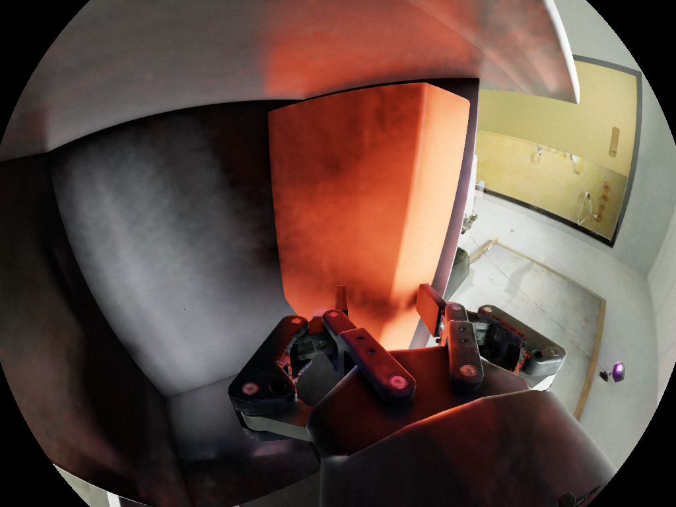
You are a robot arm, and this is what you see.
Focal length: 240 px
1. Given 9.4 centimetres, is point column 313, row 88 nearer the camera than that? Answer yes or no.
no
2. In terms of depth, which comes first from the camera: point column 178, row 201 or point column 585, row 317?
point column 178, row 201
3. what is distance of point column 443, row 68 to the camera
No need to be exact. Spell it out.
ten centimetres
4. how far away is point column 265, row 378 from the camera in this shot
No need to be exact. Spell it out.
seven centimetres
5. Estimate depth: point column 467, row 294. No need to be exact. Spell it out.
one hundred forty-two centimetres
